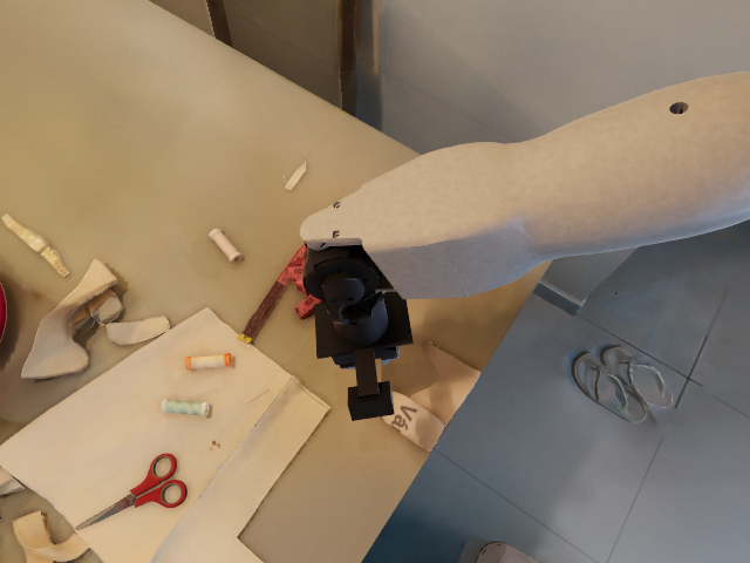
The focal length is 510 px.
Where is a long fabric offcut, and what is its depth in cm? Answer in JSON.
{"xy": [42, 243], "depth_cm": 76.5}
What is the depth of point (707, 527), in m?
1.338
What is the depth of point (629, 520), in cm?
134.5
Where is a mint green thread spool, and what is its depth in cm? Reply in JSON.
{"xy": [169, 406], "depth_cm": 65.3}
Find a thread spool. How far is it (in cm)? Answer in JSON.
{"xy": [216, 237], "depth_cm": 75.4}
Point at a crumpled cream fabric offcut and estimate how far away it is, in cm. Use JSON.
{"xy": [100, 302], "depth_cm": 71.1}
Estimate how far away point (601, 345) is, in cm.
153.4
